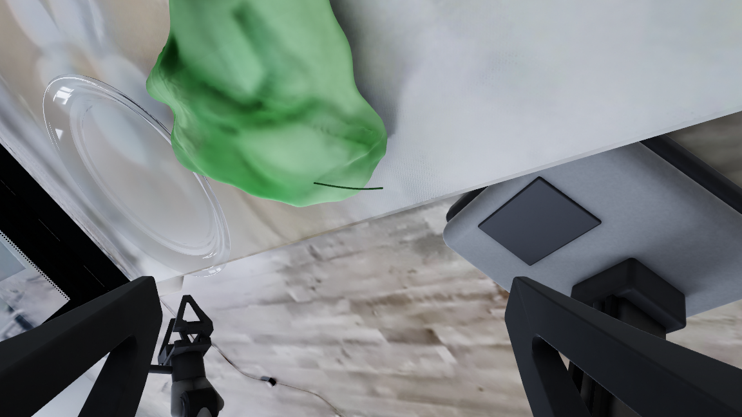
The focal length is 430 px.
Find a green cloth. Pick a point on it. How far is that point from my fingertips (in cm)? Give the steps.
Where the fingertips would meet: pixel (333, 296), depth ≈ 11.1 cm
Green cloth: pixel (249, 44), depth ≈ 20.1 cm
Forward = object depth - fingertip depth = 20.1 - 11.1 = 9.0 cm
Right of the fingertips ≈ -3.8 cm
Down from the fingertips ≈ -9.7 cm
Distance = √(forward² + right² + down²) = √(9.0² + (-3.8)² + (-9.7)²) = 13.8 cm
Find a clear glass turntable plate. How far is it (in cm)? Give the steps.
Pixel: (155, 184)
Opposite edges: (58, 75), (214, 274)
Span in the image = √((214 - 58)² + (274 - 75)²) = 253 px
True span ≈ 23.9 cm
Depth = focal length × true span / span in the image = 430 × 23.9 / 253 = 40.6 cm
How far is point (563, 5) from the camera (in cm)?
17.7
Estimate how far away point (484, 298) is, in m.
1.421
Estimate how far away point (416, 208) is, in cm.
133.5
